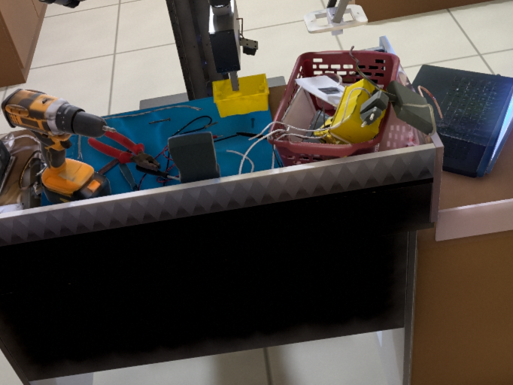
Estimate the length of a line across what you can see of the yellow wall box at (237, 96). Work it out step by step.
Real size: about 10.9 cm
Opposite edges: (213, 100), (269, 91)
Size in pixels = sqrt((269 - 213)^2 + (100 - 91)^2) = 57 px
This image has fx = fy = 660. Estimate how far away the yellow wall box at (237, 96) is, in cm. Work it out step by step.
Distance from the camera = focal length * real size / size in pixels = 660 * 10.9 / 57 = 126.2 cm
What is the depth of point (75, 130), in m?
1.031
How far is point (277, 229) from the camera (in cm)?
115.2
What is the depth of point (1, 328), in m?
1.292
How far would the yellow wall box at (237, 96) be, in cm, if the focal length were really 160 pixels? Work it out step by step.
Distance from the camera = focal length * real size / size in pixels = 160 * 10.9 / 57 = 30.6 cm
